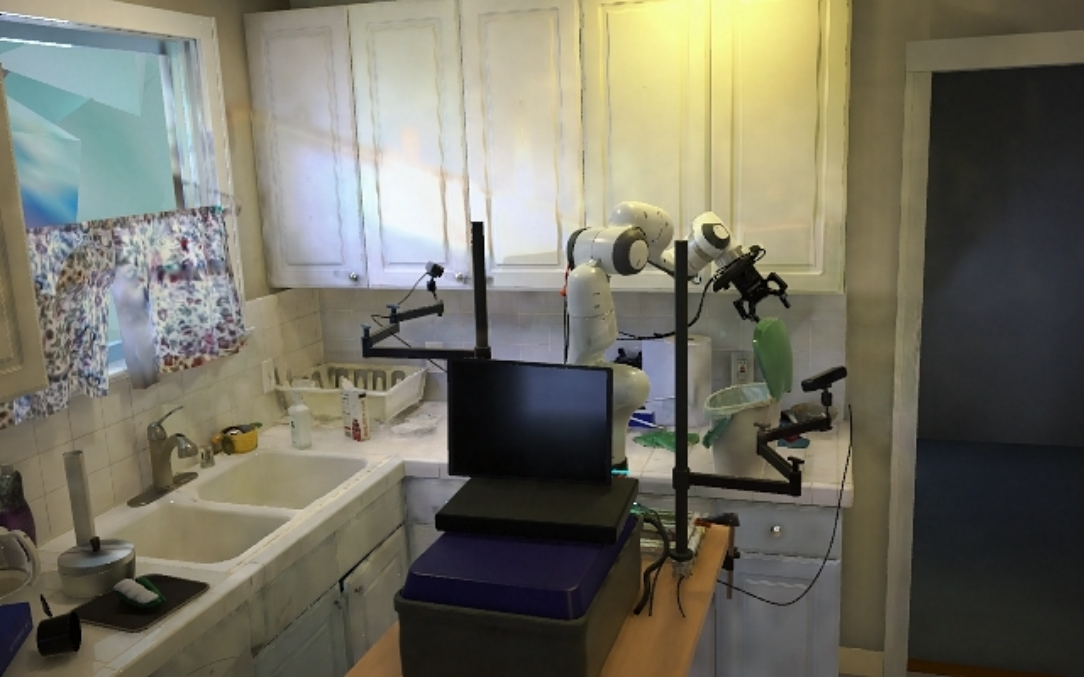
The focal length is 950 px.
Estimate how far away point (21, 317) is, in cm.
193.8
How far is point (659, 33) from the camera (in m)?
2.743
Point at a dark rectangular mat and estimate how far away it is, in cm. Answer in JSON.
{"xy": [107, 606], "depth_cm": 202.8}
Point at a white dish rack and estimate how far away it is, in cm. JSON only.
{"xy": [407, 393], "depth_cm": 341.5}
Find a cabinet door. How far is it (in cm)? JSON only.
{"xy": [288, 141], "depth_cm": 317.2}
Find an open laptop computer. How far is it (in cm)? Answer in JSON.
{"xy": [527, 440], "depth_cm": 206.9}
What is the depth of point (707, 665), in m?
2.778
